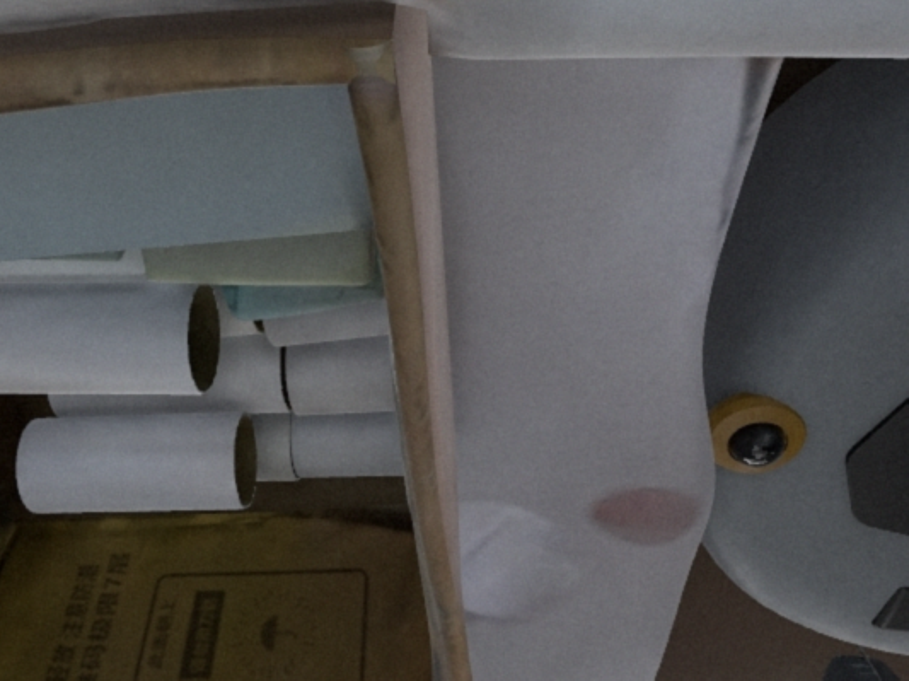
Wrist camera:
Looking at this photo, what's the depth of the white paper tube at <116, 453> (m)? -> 0.450 metres.
Looking at this photo, what's the depth of pixel <48, 661> (m)? -> 0.441 metres.
Looking at this photo, what's the depth of pixel <306, 599> (m)? -> 0.444 metres.
Looking at this photo, what's the depth of pixel <24, 623> (m)? -> 0.456 metres.
What direction, left or right, puts the gripper in line with the white paper tube at <116, 453>? -> Left.
do i go right to grab pixel <24, 623>? -> No.
In the photo, does pixel <48, 661> appear to the left of the hand? -> Yes.
